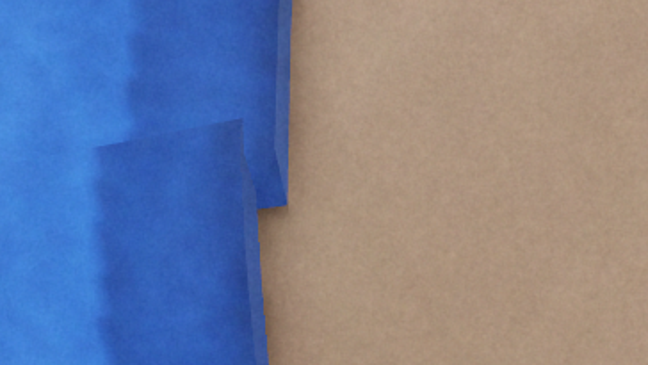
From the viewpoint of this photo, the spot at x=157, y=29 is 5.9 in away.
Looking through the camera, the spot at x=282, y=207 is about 6.3 in away.
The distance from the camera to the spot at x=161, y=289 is 6.1 in.
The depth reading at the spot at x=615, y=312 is 6.4 in.
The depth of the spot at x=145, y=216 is 6.1 in.
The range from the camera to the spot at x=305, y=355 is 6.5 in.
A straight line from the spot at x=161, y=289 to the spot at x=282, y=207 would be 0.6 in long.
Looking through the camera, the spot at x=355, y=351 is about 6.4 in away.
